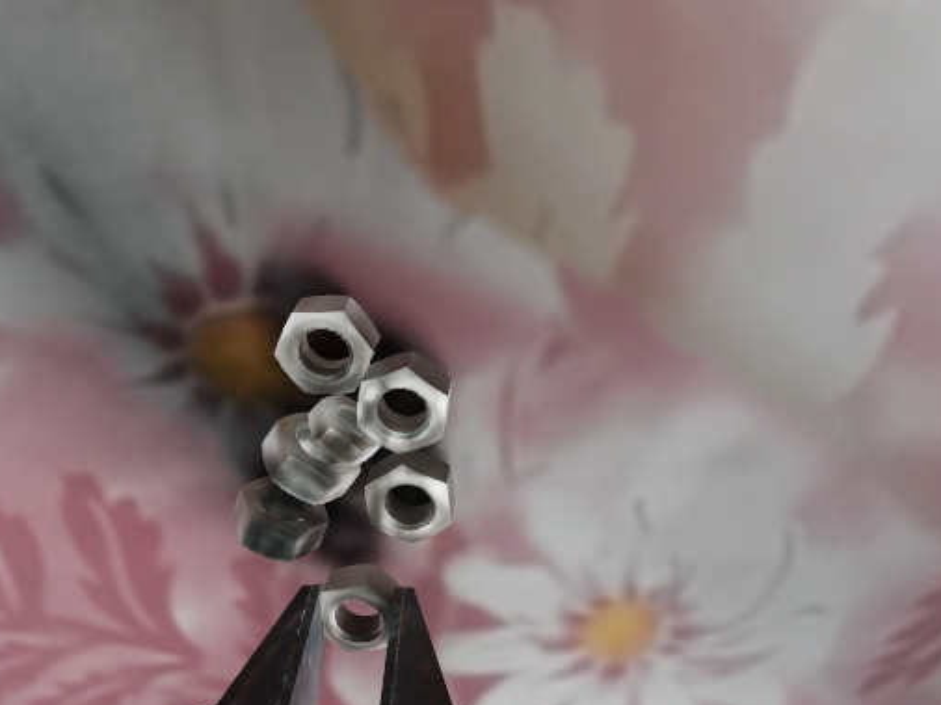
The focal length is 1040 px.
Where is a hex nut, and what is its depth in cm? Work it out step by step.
Position in the image: (344, 633)
Opposite edges: (348, 650), (365, 563)
Size in pixels = sqrt((365 - 348)**2 + (650 - 563)**2) = 89 px
True size ~ 1.2 cm
Distance from the camera = focal length * true size / size in pixels = 1040 * 1.2 / 89 = 14.0 cm
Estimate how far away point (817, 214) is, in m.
0.110
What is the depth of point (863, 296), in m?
0.114
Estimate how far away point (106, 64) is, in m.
0.110
